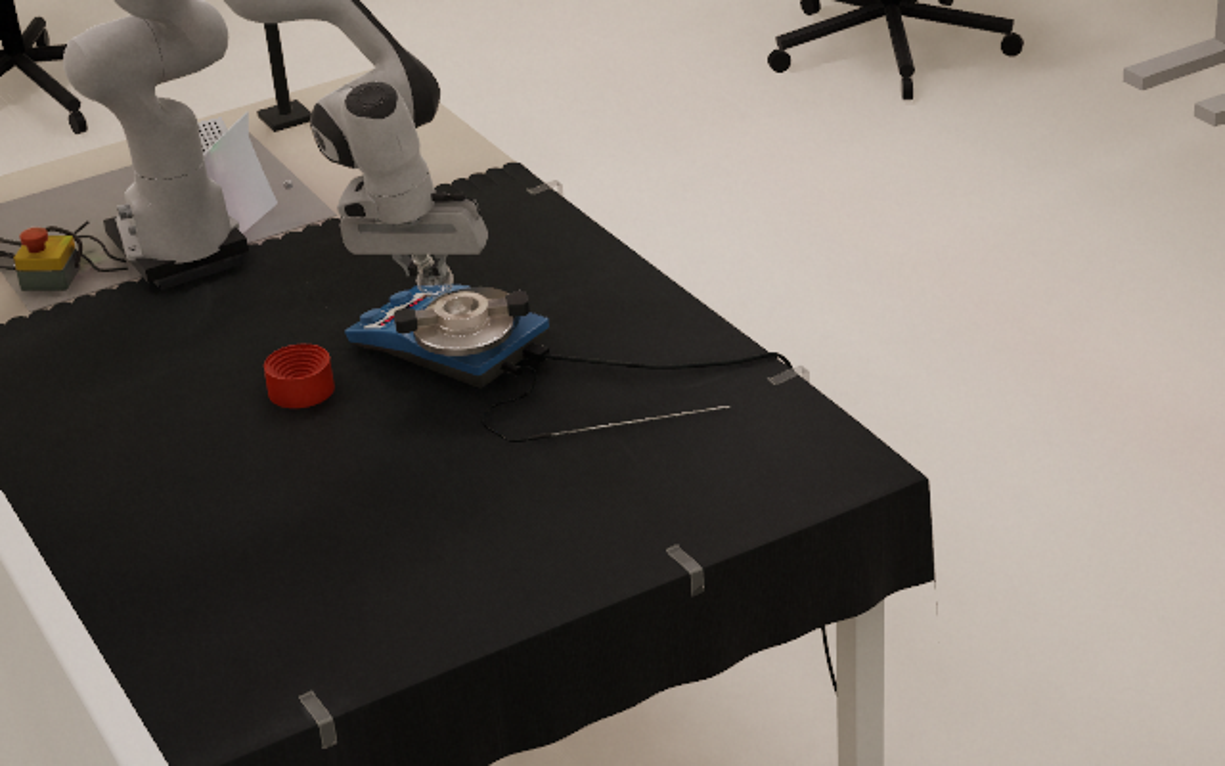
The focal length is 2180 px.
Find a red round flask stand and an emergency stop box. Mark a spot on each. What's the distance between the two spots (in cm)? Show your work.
Red round flask stand: at (303, 374), depth: about 315.0 cm
Emergency stop box: at (50, 263), depth: about 341.0 cm
Difference across the image: about 46.6 cm
Depth difference = 341.0 - 315.0 = 26.0 cm
Distance = sqrt(difference across the image^2 + depth difference^2) = sqrt(46.6^2 + 26.0^2) = 53.4 cm
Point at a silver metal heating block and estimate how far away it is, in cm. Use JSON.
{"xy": [477, 334], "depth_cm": 306.7}
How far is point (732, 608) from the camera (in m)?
2.778
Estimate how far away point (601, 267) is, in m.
3.394
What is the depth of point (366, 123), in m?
2.815
